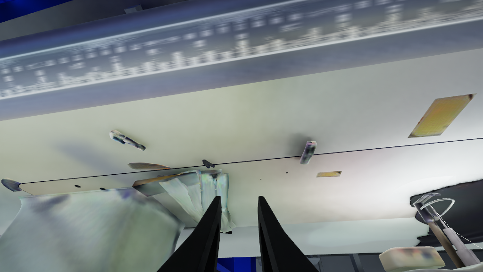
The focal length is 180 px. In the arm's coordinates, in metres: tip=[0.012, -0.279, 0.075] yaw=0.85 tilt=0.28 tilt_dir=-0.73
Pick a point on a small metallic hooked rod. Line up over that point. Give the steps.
Small metallic hooked rod: pixel (133, 142)
Where the gripper would land: (240, 146)
Gap right in the image: about -0.083 m
Gap up in the image: about 0.010 m
Image right, in the arm's axes = (cos(yaw), sin(yaw)) = (cos(0.85), sin(0.85)) = (0.660, 0.751)
Image up, in the arm's axes = (-sin(yaw), cos(yaw)) = (-0.751, 0.660)
Move = gap right * image right + gap up * image up = -0.083 * (0.660, 0.751) + 0.010 * (-0.751, 0.660) = (-0.062, -0.056) m
Goal = tip + move = (0.012, -0.279) + (-0.062, -0.056) = (-0.050, -0.335) m
Length of the move = sqrt((-0.062)^2 + (-0.056)^2) = 0.084 m
Lined up to begin with (within 0.02 m)? 0.084 >= 0.02, so no
